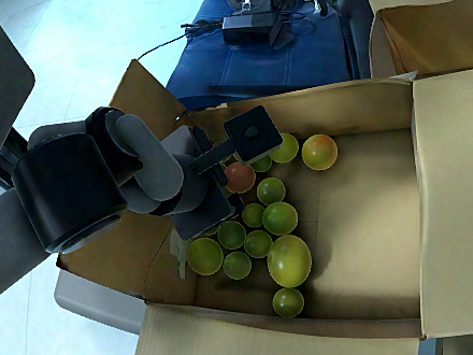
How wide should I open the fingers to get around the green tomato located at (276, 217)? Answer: 44 mm
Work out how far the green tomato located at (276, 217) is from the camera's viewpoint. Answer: 418 mm
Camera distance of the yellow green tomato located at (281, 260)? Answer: 378 mm
